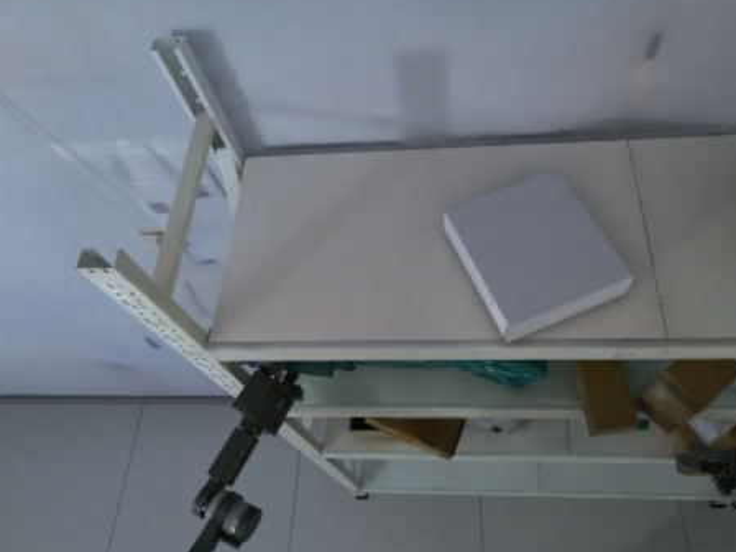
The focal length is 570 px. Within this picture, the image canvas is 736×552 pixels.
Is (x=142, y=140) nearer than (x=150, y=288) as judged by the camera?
No

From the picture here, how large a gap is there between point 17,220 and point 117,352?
0.91m

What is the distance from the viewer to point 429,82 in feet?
3.08

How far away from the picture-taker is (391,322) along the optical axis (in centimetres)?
87.9

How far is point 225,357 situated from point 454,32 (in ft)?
2.04

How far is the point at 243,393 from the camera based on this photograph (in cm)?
95.6

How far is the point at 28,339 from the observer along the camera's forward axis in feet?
6.98

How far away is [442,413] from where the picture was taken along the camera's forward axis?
1.17 meters

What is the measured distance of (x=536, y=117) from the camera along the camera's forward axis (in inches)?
39.02

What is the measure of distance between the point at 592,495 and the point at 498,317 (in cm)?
165.5

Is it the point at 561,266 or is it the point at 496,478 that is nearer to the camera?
the point at 561,266

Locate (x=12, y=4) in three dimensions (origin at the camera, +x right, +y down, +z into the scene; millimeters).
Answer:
(-525, -402, 864)

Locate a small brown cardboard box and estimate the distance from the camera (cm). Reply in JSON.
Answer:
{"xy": [613, 414], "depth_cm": 105.0}

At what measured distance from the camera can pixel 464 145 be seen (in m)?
1.03

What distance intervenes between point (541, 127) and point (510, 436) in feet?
3.01

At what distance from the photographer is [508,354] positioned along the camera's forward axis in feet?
2.79

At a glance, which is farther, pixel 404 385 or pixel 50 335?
pixel 50 335

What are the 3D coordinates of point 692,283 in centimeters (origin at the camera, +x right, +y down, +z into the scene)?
(49.3, 1.1, 83.6)
